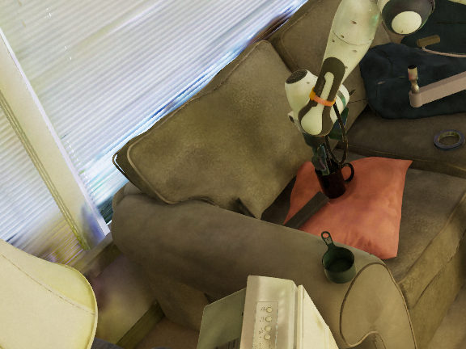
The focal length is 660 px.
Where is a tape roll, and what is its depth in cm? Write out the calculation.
Position in the image: (437, 138)
Edge pixels: (433, 140), (464, 140)
Size in the image = 464 - 433 = 31 px
Real size ≈ 10.8 cm
Distance = focal length · real size / size in the image = 660 · 10.8 / 31 = 229.9 cm
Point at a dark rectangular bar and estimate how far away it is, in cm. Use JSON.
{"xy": [309, 209], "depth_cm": 209.8}
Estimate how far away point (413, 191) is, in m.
2.286
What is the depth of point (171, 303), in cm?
238.1
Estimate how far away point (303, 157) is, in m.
2.365
